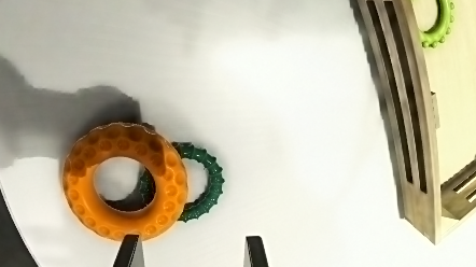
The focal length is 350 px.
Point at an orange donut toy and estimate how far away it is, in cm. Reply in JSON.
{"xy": [116, 143], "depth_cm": 21.1}
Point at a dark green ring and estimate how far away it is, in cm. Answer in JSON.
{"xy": [209, 165], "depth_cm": 24.9}
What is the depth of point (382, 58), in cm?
23.9
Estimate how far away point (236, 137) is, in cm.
25.7
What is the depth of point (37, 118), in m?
0.219
